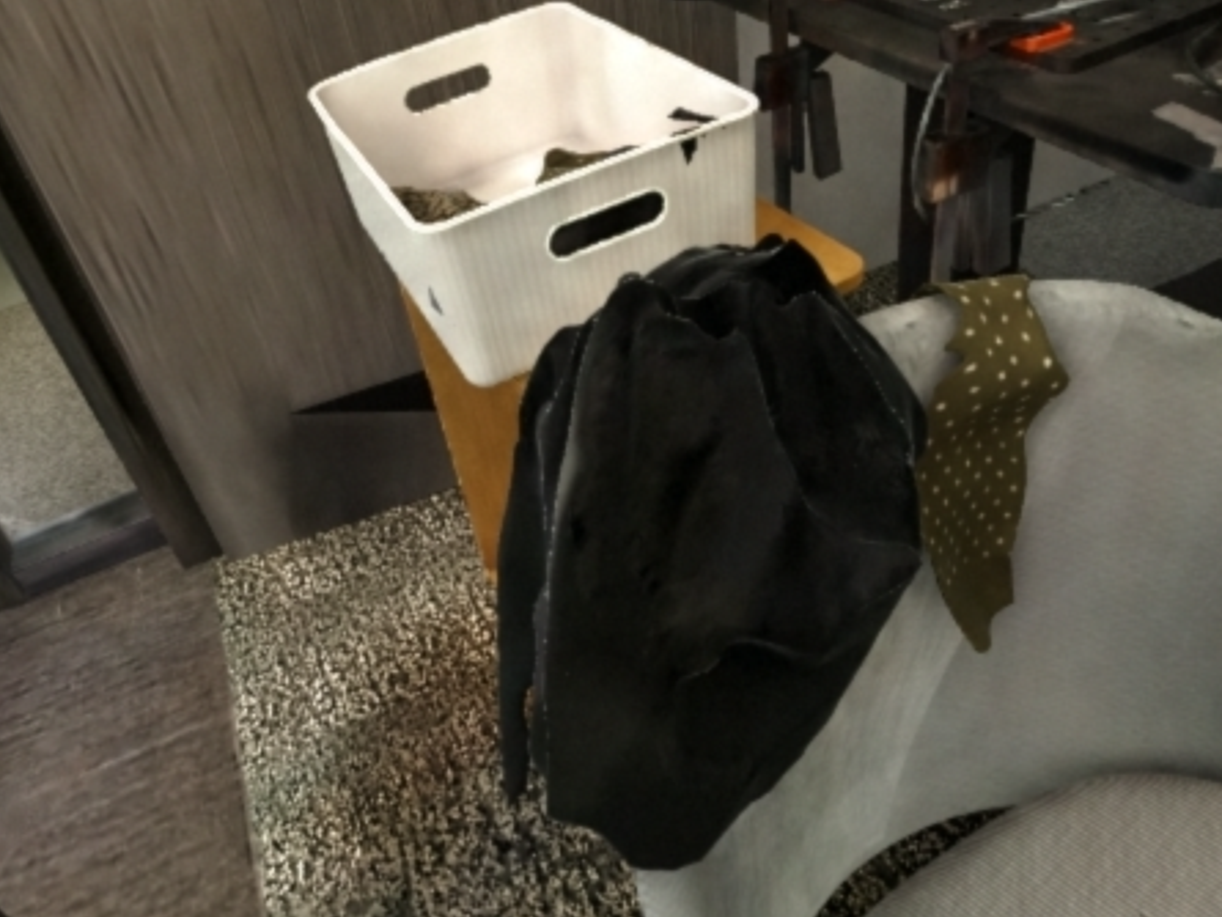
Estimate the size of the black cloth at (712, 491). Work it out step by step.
True size ~ 30.0 cm
Edges: (695, 862), (724, 244)
Apparent size = sqrt((724 - 695)**2 + (862 - 244)**2) = 619 px
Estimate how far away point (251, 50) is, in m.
1.202
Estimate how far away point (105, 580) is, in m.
1.681
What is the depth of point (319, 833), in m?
1.253
